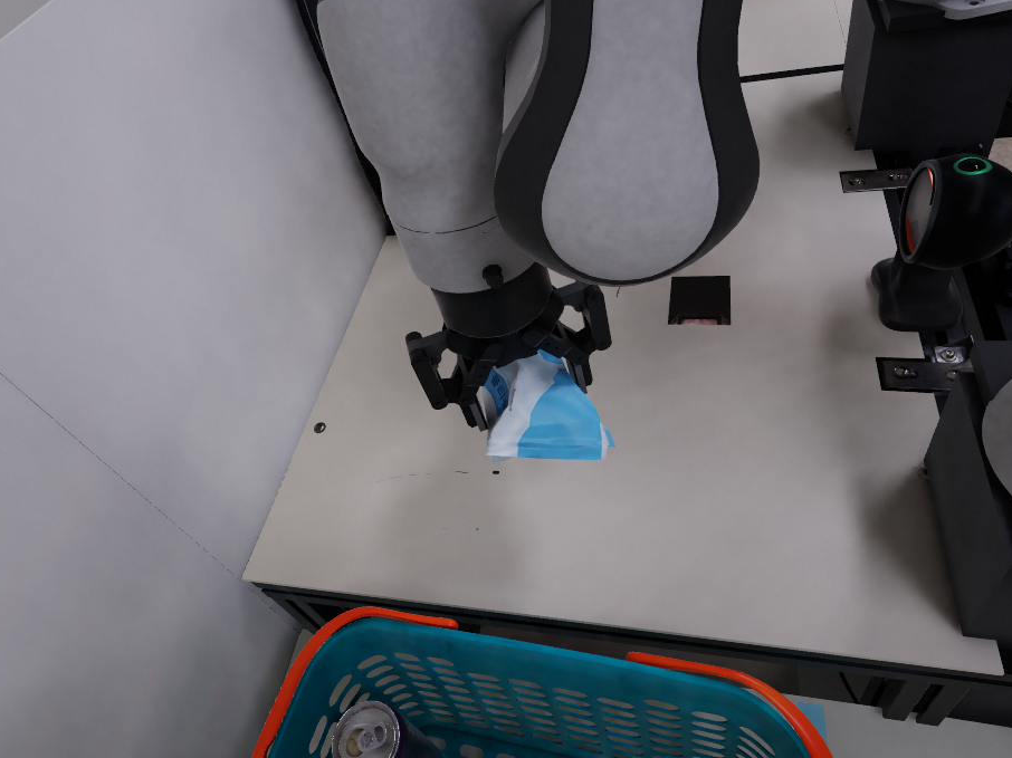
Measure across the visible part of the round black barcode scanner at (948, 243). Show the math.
Actual size ≈ 16.3 cm
Edges: (913, 331), (984, 157)
Apparent size = sqrt((984 - 913)^2 + (331 - 157)^2) = 188 px
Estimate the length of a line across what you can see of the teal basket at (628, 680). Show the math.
Actual size ≈ 34.1 cm
Edges: (283, 682), (763, 682)
Apparent size = 763 - 283 = 480 px
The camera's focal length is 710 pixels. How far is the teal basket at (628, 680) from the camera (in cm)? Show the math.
Depth = focal length * actual size / apparent size = 710 * 34.1 / 480 = 50.4 cm
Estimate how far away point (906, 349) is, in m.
0.644
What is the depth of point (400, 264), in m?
0.910
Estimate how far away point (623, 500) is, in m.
0.613
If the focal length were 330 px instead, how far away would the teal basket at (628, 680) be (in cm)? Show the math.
Depth = focal length * actual size / apparent size = 330 * 34.1 / 480 = 23.4 cm
